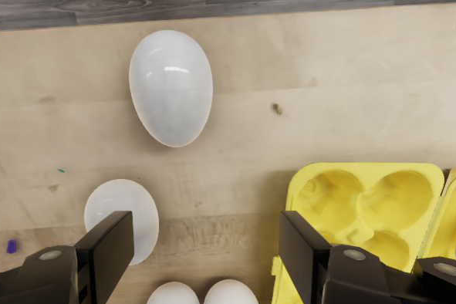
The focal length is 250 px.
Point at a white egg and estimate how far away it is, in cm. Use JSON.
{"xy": [155, 89], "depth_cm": 11.8}
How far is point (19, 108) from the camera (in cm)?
16.2
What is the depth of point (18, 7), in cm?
93.0
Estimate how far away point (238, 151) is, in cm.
17.7
